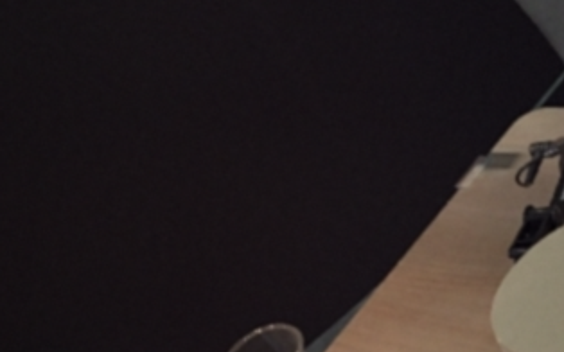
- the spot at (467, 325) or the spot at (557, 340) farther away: spot at (467, 325)
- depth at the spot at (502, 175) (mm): 1177
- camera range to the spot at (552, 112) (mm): 1216
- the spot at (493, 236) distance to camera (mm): 1112
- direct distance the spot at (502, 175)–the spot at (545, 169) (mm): 43
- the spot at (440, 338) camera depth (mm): 1041
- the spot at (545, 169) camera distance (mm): 1150
